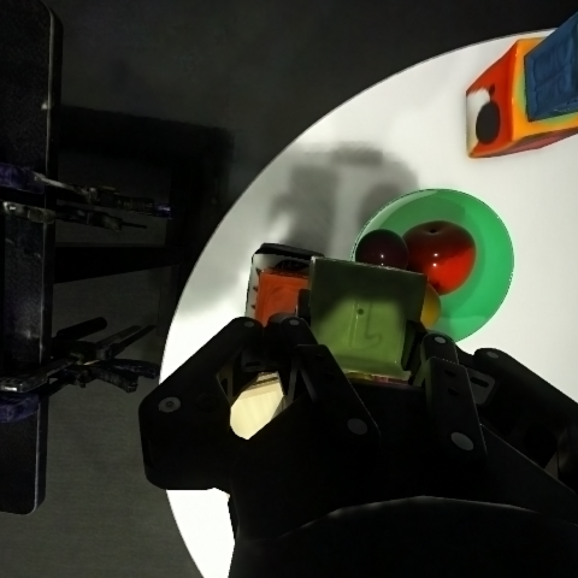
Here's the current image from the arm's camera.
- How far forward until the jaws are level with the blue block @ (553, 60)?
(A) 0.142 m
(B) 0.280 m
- (A) 0.142 m
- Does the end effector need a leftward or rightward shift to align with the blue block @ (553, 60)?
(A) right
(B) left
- (A) right
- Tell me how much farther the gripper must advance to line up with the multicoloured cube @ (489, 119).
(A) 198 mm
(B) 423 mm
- (A) 198 mm
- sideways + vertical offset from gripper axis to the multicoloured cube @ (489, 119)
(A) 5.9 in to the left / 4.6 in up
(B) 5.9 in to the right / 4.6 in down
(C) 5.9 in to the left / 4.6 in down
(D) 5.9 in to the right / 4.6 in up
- (D) 5.9 in to the right / 4.6 in up
